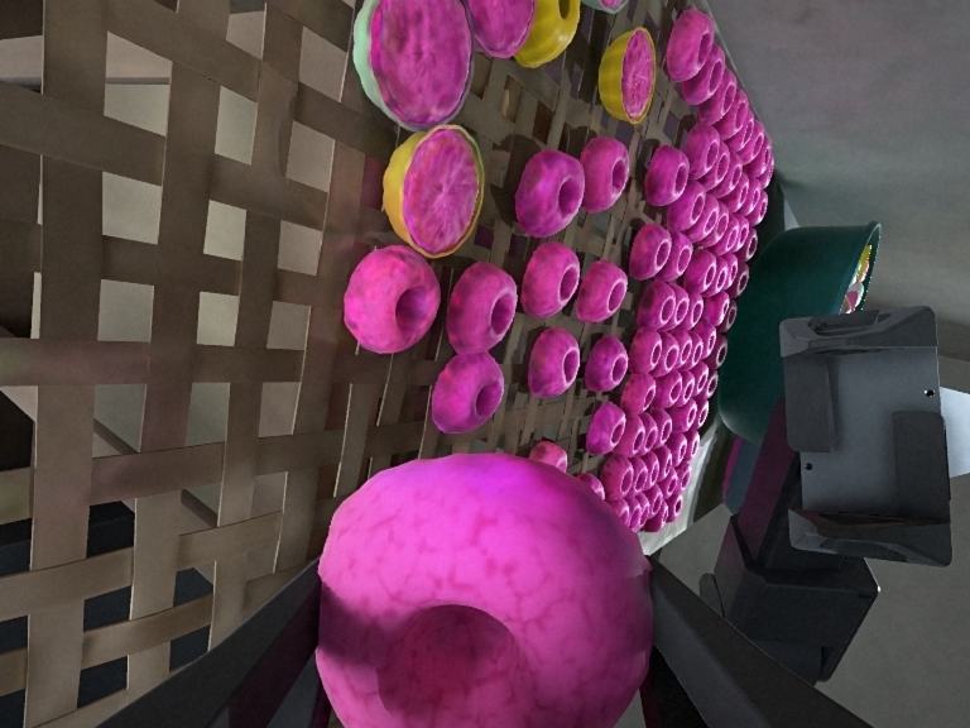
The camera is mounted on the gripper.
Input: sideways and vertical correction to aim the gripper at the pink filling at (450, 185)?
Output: 1.9 centimeters to the left, 3.9 centimeters up
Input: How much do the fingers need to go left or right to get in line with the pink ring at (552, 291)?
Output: 4.6 centimeters to the right
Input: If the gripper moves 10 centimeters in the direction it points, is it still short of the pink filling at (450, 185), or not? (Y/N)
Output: Y
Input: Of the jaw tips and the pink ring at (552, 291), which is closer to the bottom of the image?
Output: the jaw tips
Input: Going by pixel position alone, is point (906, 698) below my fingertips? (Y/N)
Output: Y
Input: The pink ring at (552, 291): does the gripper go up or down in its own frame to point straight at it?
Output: down
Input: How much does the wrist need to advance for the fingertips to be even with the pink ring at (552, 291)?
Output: 31.7 centimeters
